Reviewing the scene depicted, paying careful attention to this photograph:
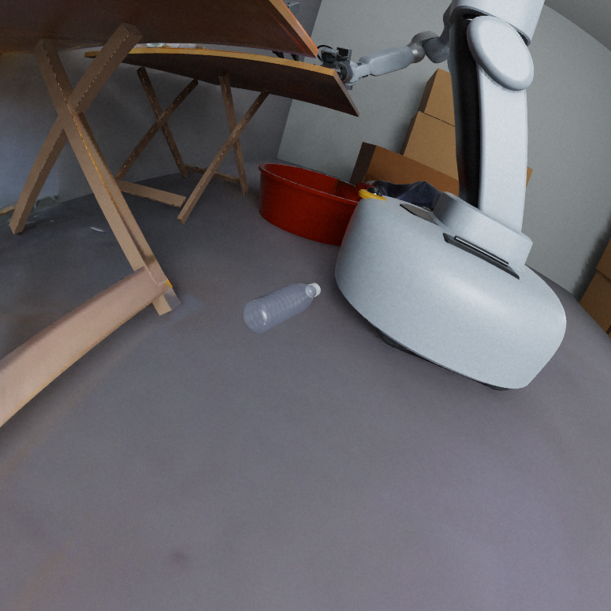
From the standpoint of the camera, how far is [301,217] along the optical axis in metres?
1.09

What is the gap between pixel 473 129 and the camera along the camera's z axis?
0.56 meters

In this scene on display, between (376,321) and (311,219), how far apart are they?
0.57 metres

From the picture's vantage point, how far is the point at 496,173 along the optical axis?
563 mm

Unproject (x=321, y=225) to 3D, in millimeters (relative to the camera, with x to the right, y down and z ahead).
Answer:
(56, -271, 1101)

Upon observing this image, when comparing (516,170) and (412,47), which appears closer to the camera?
(516,170)

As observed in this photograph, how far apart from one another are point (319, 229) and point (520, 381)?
78.1 cm

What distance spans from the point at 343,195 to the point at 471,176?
88.8 centimetres

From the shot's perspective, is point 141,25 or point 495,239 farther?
point 495,239

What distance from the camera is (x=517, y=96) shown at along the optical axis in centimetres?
47.8

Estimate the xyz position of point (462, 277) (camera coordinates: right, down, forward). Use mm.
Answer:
(269, -50, 521)

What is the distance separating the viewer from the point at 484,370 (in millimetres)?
570

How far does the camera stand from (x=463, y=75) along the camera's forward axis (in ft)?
1.72

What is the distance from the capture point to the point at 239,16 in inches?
11.90

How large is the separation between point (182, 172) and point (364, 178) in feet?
3.09

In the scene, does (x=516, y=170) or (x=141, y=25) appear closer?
(x=141, y=25)

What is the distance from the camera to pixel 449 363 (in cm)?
58.2

